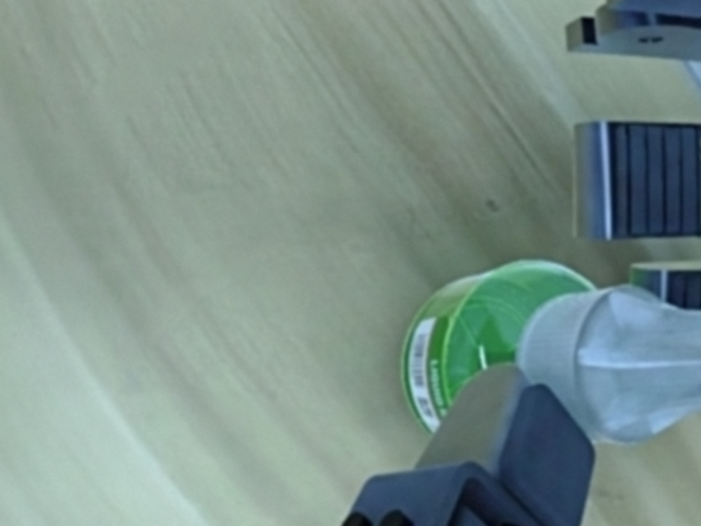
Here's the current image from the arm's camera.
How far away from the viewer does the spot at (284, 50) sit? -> 144 millimetres.
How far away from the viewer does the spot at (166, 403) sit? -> 133 millimetres.
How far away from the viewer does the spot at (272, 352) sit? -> 137 millimetres.
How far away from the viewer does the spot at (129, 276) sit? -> 135 millimetres.
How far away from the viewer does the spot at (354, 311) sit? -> 140 millimetres.
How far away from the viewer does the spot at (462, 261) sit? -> 145 millimetres.
